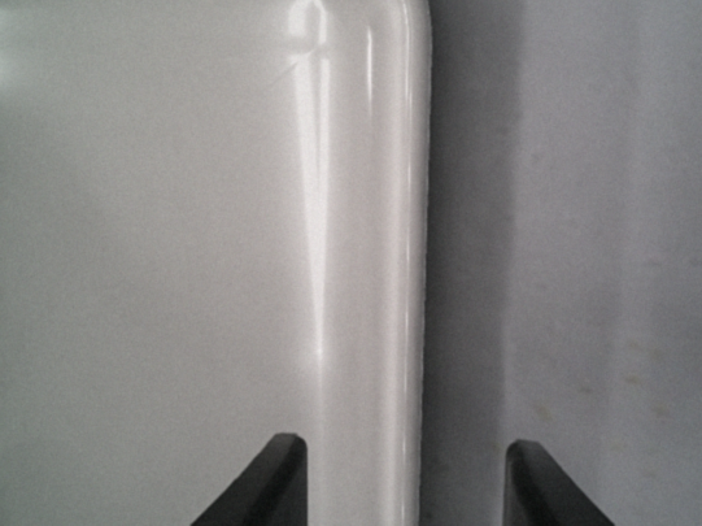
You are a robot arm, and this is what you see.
Question: For this frame, decide whether the end effector is aligned with the spot at pixel (219, 186) to within 3 centimetres.
Answer: no

Question: Would the hand remain short of the spot at pixel (100, 301) following a 5 centimetres forward move along its axis?
Answer: yes

Question: How far apart are the fingertips and the spot at pixel (203, 386) in cm? Roughly is fine. Digits only.
Answer: 8

Question: Is the pointing axis of your fingers within 4 centimetres of the spot at pixel (100, 301)?
Answer: no

Question: Ignoring left-right and up-down, how far ahead of the fingers along the tool axis is the spot at pixel (219, 186) in cm? Roughly is fine. Digits only.
Answer: 5

